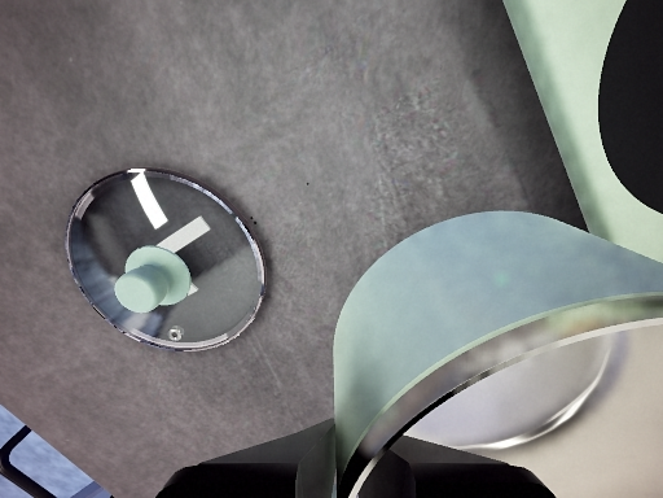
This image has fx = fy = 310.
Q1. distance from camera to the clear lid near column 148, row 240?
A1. Measured from the camera, the clear lid near column 148, row 240 is 22.9 cm away.

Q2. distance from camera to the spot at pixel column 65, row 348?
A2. Measured from the camera, the spot at pixel column 65, row 348 is 29.5 cm away.

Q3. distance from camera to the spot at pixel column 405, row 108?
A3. Measured from the camera, the spot at pixel column 405, row 108 is 20.7 cm away.

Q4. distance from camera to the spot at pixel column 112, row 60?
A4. Measured from the camera, the spot at pixel column 112, row 60 is 20.4 cm away.

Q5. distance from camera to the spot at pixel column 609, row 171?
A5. Measured from the camera, the spot at pixel column 609, row 171 is 16.3 cm away.

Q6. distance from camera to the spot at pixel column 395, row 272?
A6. Measured from the camera, the spot at pixel column 395, row 272 is 13.2 cm away.

